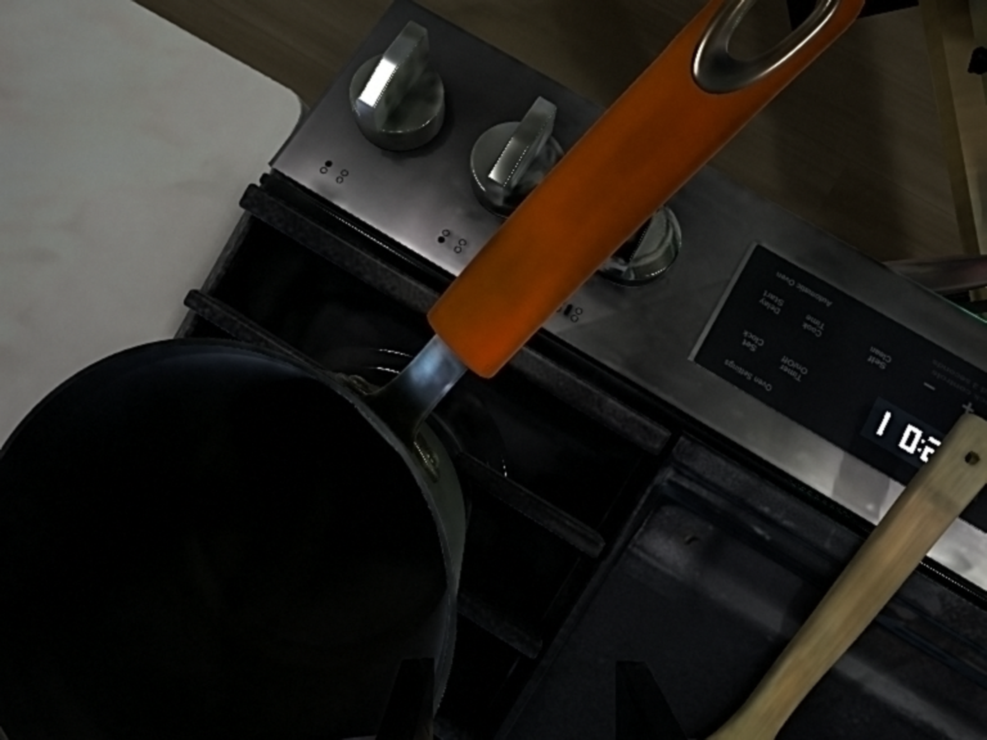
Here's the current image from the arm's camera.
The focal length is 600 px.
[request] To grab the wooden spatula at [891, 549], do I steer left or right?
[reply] The wooden spatula at [891, 549] lies to the gripper's right.
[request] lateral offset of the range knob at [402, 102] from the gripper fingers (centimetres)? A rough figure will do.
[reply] The horizontal offset in the image from the tool tip to the range knob at [402, 102] is 6 cm to the left.
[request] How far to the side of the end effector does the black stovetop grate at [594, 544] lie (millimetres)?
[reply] The lateral shift required before the jaws line up with the black stovetop grate at [594, 544] is 43 mm to the right.
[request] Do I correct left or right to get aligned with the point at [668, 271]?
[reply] In the photo, the point at [668, 271] is found to the right of the gripper.
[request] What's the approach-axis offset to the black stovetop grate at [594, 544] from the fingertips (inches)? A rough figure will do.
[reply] Ignoring sideways offset, the black stovetop grate at [594, 544] is ahead of the fingertips along the gripper's pointing direction by 6 in.
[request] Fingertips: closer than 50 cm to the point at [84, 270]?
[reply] yes
